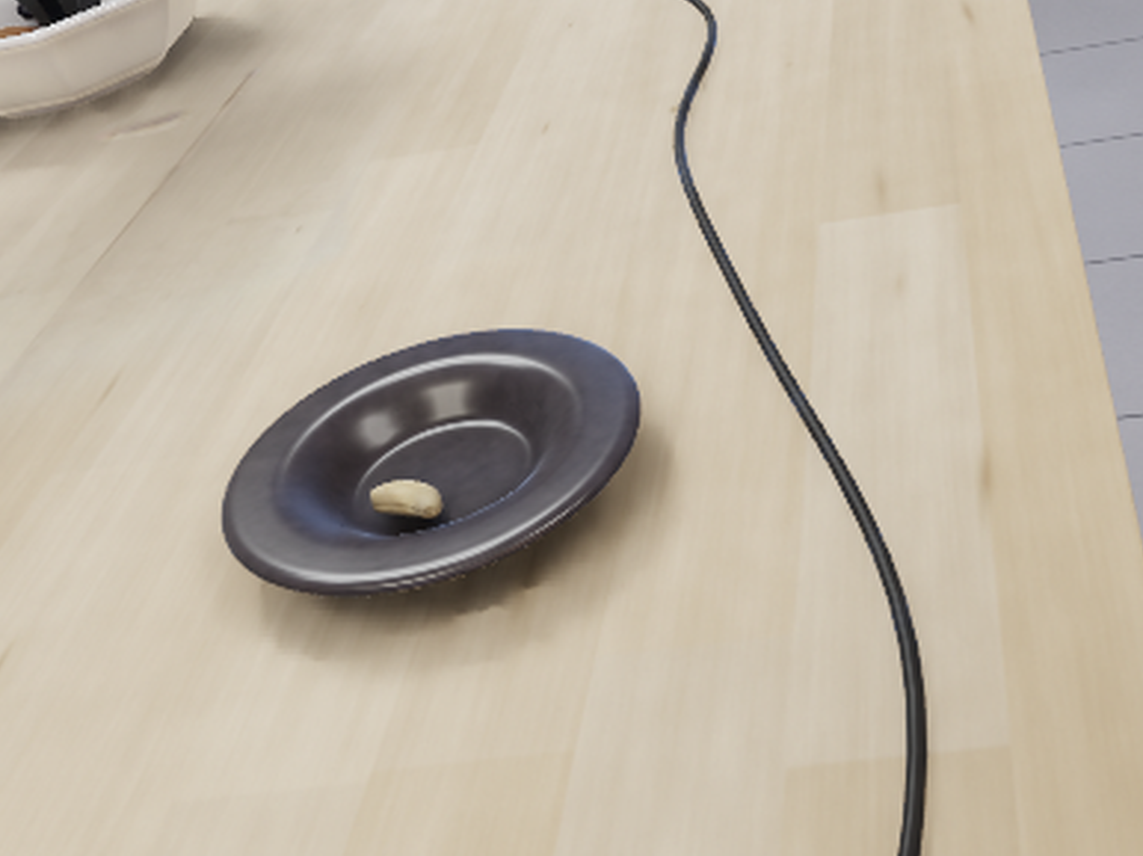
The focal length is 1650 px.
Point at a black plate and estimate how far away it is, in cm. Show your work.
Location: (501, 416)
Endpoints: (222, 532), (639, 393)
Apparent size = √((639 - 222)² + (532 - 393)²) = 440 px
True size ≈ 10.7 cm
Depth = focal length × true size / apparent size = 1650 × 10.7 / 440 = 40.1 cm
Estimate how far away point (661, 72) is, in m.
0.650
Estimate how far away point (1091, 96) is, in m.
2.317
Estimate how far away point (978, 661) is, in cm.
34.1
